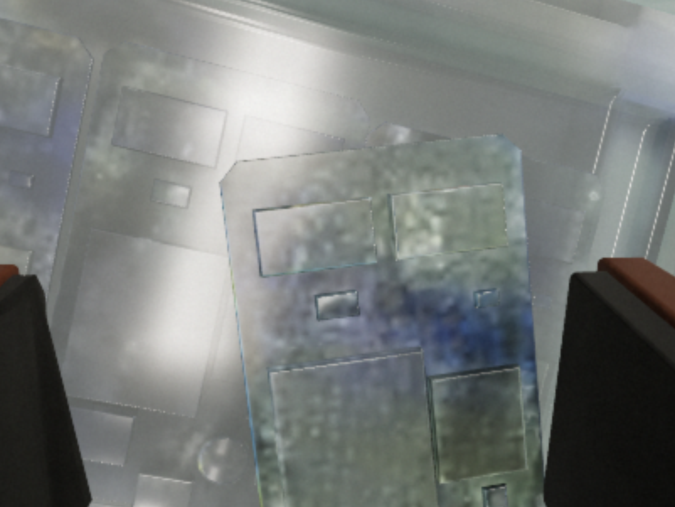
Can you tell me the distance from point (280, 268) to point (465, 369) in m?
0.026

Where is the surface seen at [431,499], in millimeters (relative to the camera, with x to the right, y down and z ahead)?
(11, 29, 83)

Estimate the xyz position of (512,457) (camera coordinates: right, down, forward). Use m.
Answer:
(0.021, 0.025, 0.085)

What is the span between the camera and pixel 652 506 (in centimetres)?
4.9

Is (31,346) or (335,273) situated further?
(335,273)

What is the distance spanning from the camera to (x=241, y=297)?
3.14 inches

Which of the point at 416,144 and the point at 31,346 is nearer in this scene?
the point at 31,346

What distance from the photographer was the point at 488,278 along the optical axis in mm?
84

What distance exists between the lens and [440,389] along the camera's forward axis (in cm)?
8.3

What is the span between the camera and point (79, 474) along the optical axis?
6.7cm

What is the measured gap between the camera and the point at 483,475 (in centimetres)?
8.4

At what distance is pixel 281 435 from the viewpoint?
8.0 centimetres

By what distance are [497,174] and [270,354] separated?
1.34 inches

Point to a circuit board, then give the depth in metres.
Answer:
(354, 469), 0.081 metres

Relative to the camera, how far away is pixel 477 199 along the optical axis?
0.266 ft
